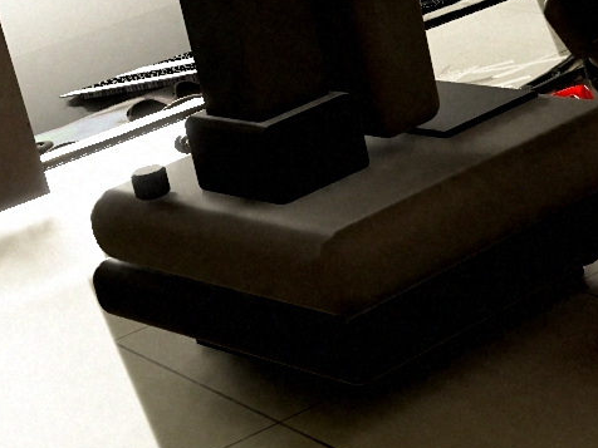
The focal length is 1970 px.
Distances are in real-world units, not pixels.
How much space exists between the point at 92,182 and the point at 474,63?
662mm

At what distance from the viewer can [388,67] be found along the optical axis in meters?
2.13

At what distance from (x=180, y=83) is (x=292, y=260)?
174.8 centimetres

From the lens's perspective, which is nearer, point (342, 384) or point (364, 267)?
point (364, 267)

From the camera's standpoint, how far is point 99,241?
2272mm

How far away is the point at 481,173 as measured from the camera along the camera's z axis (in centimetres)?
205.5

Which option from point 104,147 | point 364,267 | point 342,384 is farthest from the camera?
point 104,147

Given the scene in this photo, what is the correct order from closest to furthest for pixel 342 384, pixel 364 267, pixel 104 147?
pixel 364 267 < pixel 342 384 < pixel 104 147

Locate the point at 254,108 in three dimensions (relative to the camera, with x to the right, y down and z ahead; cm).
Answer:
(-4.7, -12.1, 207.9)

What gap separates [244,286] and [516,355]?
0.982 feet

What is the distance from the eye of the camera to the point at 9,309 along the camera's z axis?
2588 millimetres

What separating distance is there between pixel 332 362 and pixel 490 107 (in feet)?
1.38

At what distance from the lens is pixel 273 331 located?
2.04 m

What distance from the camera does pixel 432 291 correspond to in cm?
200.8

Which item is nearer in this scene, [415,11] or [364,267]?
[364,267]

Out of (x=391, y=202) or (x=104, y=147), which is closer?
(x=391, y=202)

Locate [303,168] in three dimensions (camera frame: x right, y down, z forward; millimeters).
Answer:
(5, -58, 2085)

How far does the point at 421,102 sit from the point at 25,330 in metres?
0.64

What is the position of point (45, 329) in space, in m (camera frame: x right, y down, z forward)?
(-0.316, 0.132, 2.486)

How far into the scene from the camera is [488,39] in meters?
3.36

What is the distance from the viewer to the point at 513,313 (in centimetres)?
219.9

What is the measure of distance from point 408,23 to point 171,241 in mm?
350

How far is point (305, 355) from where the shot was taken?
200.5 centimetres
